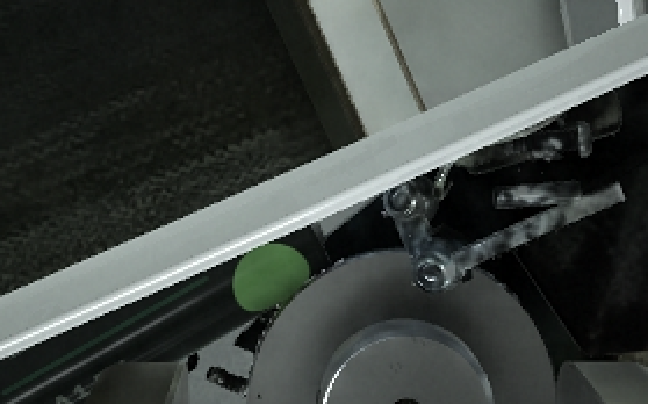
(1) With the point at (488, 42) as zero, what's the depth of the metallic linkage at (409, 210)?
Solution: -12.5 centimeters
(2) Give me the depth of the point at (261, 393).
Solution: 18.1 centimeters
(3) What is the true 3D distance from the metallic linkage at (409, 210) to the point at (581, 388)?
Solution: 8.2 centimeters
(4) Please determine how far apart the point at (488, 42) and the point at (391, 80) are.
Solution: 30.2 centimeters
